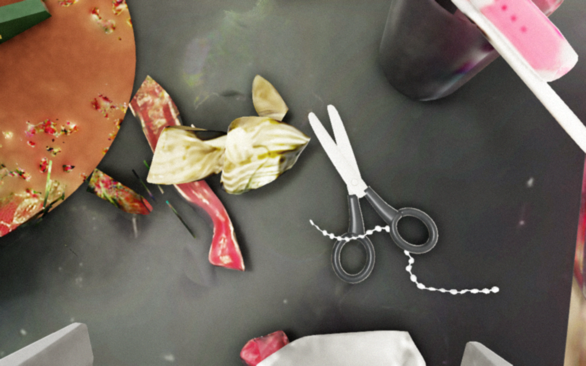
1. I need the actual distance from the black handled scissors at <353, 176> to the tall black cup at <439, 59>, not the on-screen one. No need to be exact. Tell me briefly.
Roughly 4 in.
2. is the white bead string at <408, 268> nearer to camera compared to the tall black cup at <439, 59>
no
3. Say the depth of the black handled scissors at <353, 176>. No need to be exact. Tell me briefly.
Roughly 11 in from the viewpoint.
